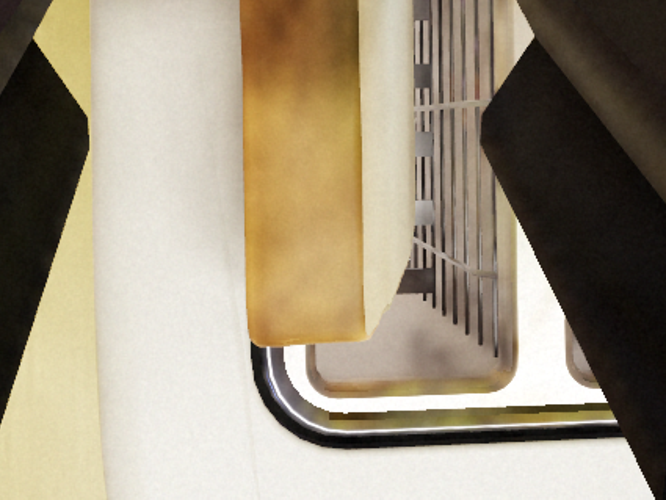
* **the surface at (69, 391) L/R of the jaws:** left
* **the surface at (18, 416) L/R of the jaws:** left
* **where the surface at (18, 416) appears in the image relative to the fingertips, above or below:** below
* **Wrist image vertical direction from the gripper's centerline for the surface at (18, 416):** down
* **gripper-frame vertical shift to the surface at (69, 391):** down 16.2 cm
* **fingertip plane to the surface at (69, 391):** 19.0 cm
